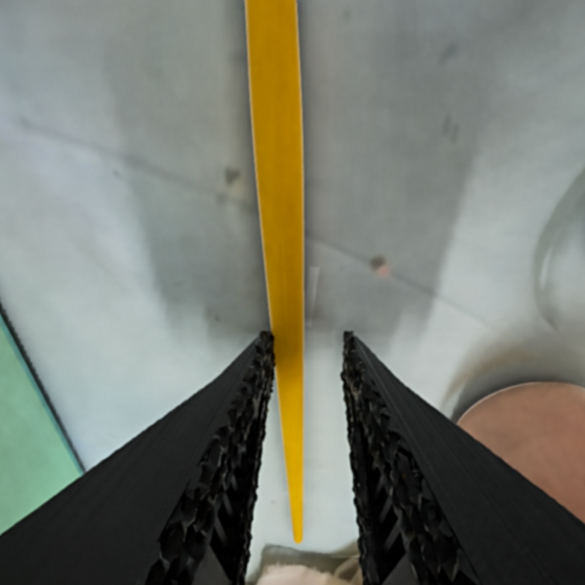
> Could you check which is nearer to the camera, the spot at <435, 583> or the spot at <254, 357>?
spot at <435, 583>
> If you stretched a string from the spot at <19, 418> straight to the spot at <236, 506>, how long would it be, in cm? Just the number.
11.3
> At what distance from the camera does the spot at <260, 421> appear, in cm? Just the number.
7.9
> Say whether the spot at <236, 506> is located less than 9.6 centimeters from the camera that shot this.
Yes.
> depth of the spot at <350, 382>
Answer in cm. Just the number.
8.1
